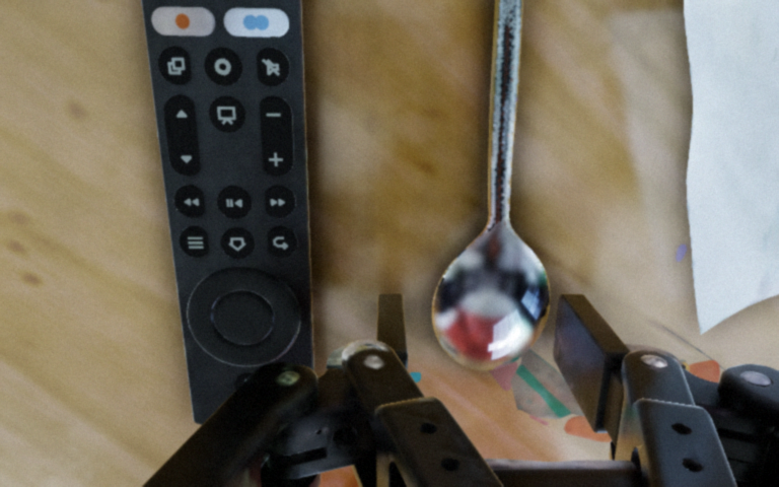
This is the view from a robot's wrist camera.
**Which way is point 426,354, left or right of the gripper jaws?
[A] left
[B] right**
[A] left

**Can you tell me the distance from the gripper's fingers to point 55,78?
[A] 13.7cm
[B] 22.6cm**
[A] 13.7cm

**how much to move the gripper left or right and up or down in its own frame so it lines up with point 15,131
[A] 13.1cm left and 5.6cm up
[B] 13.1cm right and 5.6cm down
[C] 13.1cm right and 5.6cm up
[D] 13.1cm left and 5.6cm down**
[A] 13.1cm left and 5.6cm up

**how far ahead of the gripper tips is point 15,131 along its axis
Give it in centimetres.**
0.6cm

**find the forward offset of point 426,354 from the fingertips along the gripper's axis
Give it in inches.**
0.2in

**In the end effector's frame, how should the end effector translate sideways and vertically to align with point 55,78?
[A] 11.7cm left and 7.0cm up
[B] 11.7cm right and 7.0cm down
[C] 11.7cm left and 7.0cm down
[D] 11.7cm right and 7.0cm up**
[A] 11.7cm left and 7.0cm up

